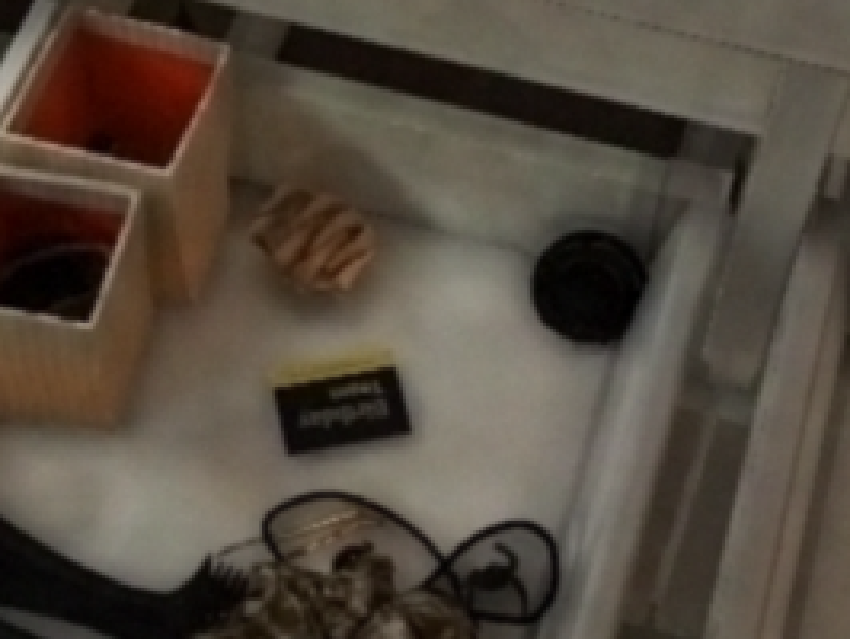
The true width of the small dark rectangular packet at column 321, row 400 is 52 mm.
